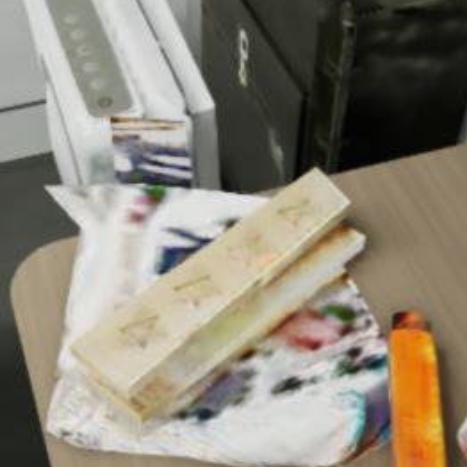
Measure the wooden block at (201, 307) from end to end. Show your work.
True span: about 20.6 cm
Opposite edges: (96, 391), (343, 195)
Span in the image = sqrt((343 - 96)^2 + (391 - 195)^2) = 315 px
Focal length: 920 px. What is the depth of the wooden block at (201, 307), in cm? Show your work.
Distance = focal length * true span / span in the image = 920 * 20.6 / 315 = 60.2 cm
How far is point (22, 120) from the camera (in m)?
1.800
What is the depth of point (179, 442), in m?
0.546
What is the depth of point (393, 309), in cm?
61.7
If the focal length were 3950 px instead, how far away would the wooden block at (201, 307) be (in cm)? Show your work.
Distance = focal length * true span / span in the image = 3950 * 20.6 / 315 = 258.3 cm
